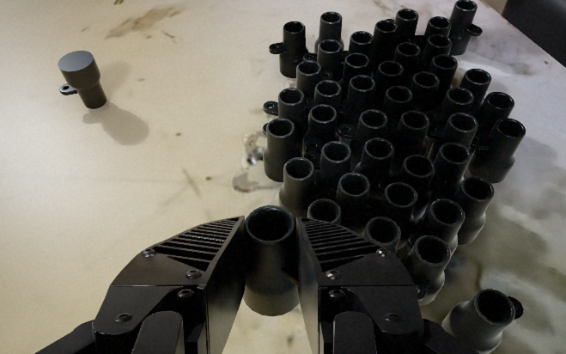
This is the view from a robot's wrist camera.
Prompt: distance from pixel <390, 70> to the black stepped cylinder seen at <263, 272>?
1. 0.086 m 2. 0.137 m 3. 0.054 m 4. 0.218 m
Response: 4

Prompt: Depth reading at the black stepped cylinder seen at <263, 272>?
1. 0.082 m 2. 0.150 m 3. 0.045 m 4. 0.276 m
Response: 2

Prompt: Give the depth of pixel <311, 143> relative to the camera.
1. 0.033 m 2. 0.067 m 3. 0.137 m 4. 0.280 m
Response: 4

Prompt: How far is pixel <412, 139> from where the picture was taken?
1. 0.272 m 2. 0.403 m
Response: 1

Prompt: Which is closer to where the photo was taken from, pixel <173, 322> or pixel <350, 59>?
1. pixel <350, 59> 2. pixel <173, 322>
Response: 2

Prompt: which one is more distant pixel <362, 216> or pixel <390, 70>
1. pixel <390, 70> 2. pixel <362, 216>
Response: 1

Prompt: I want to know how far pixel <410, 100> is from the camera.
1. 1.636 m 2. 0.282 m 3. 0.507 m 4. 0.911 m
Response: 2

